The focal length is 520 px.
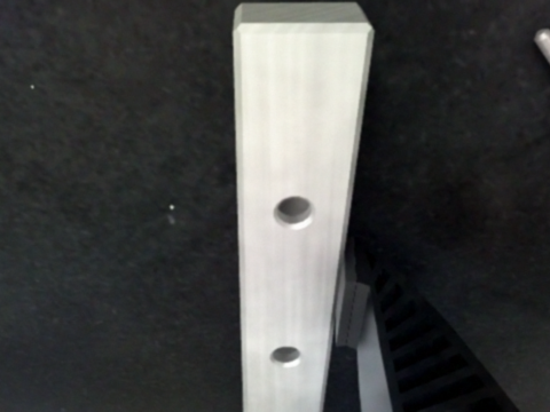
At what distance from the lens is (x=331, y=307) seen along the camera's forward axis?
9.6cm

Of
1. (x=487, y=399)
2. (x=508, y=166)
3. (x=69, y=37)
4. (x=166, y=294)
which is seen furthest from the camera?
(x=166, y=294)

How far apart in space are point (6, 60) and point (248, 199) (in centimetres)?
6.2

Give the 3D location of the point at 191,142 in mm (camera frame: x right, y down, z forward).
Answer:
(-19, -14, 116)

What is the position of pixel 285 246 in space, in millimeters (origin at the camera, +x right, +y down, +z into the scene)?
(2, 7, 87)

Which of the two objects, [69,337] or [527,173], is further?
[69,337]

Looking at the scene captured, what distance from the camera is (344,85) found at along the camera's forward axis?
7.0 cm

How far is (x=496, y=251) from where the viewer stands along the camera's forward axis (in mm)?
137

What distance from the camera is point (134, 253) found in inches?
5.36

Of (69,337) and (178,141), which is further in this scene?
(69,337)

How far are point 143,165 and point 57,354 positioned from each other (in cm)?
8.1

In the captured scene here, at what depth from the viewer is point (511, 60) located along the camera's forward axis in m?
0.11

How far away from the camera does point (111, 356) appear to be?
0.16 meters

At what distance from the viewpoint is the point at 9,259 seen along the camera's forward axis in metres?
0.14

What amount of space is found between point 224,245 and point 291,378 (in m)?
0.04

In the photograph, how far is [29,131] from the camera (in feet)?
0.37

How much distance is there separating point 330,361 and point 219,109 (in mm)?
94

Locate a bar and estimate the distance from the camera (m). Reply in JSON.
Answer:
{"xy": [282, 264], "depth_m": 0.089}
